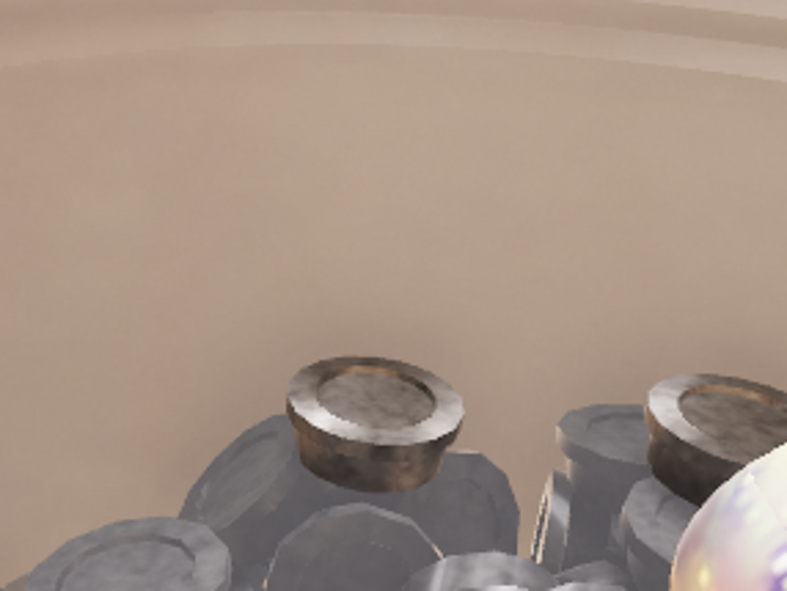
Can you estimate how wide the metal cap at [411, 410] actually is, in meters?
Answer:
Approximately 0.022 m.
